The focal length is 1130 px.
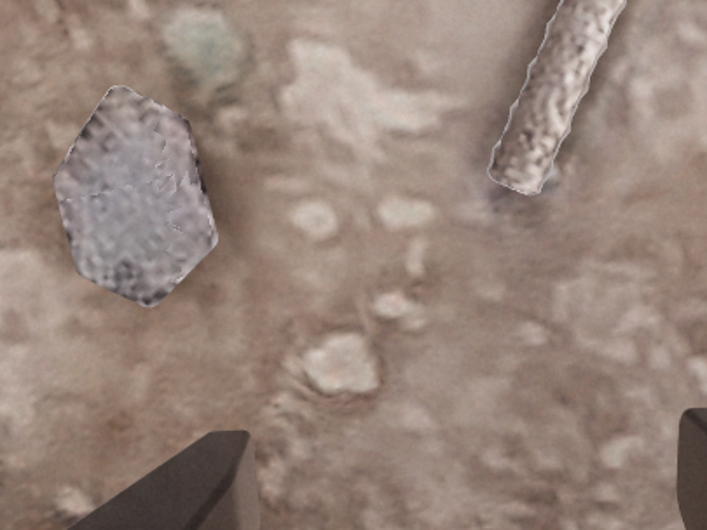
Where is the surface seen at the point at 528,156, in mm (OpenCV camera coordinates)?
(26, -16, 165)

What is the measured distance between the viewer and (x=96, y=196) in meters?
0.172

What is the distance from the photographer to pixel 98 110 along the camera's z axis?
171mm

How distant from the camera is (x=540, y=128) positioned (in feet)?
0.541

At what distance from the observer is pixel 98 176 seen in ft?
0.563

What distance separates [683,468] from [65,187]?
0.104 metres

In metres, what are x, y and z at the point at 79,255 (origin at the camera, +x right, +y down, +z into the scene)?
(-0.042, -0.001, 0.173)

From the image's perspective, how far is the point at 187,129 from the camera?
17.1 centimetres

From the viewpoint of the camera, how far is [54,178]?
0.173 metres

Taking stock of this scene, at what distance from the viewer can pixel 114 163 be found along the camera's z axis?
171 mm

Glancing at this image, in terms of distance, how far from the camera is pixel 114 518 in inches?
3.30
